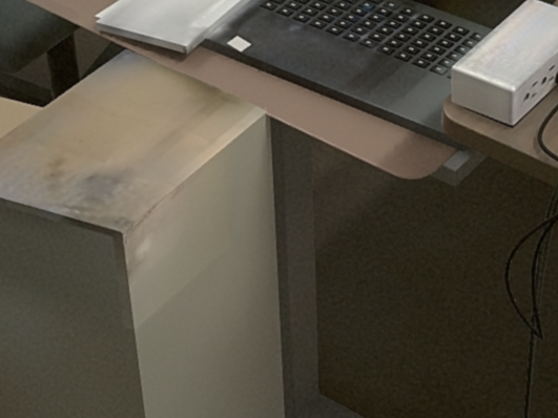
Depth of the white power outlet box at (536,55) from the viewer? No need to be exact.

about 1.7m

Could you work out the distance between the point at (424,190) and the white power outlet box at (536,55)? No need to be exact.

about 1.3m

what is distance of the point at (136,294) to the camera
No need to be exact.

about 1.9m

Estimate how far from the lens the point at (33,239) is. No need to be exact.

about 1.9m

